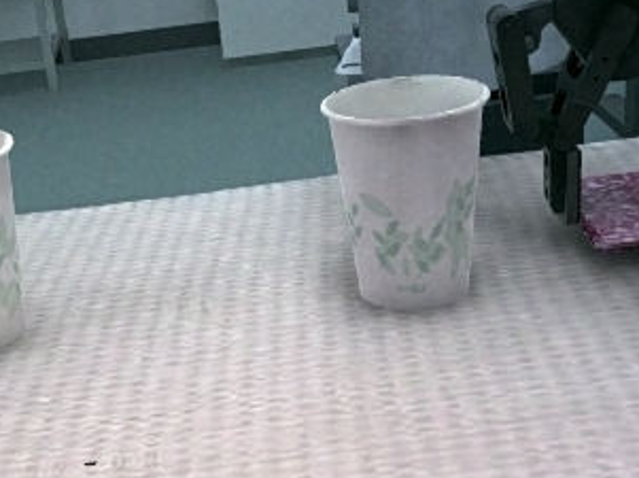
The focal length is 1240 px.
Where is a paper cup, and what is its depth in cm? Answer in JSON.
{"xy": [427, 128], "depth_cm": 50.5}
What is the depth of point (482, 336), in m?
0.521
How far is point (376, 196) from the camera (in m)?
0.527
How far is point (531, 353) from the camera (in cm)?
50.2
